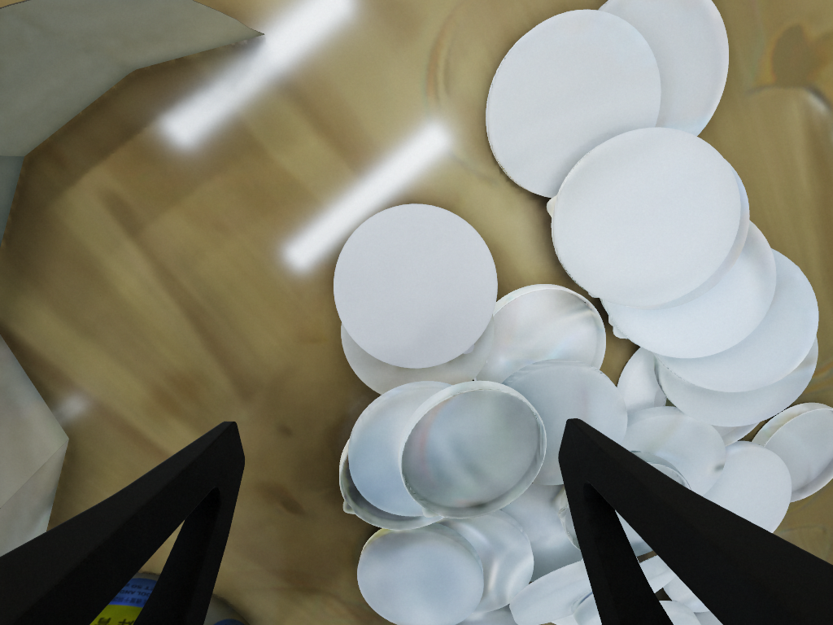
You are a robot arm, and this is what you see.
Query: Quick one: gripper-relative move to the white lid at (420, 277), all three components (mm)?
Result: right 6 millimetres; up 20 millimetres; forward 52 millimetres
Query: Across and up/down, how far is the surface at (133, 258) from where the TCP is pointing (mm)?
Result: left 86 millimetres; up 28 millimetres
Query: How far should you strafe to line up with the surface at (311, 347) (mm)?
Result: left 33 millimetres
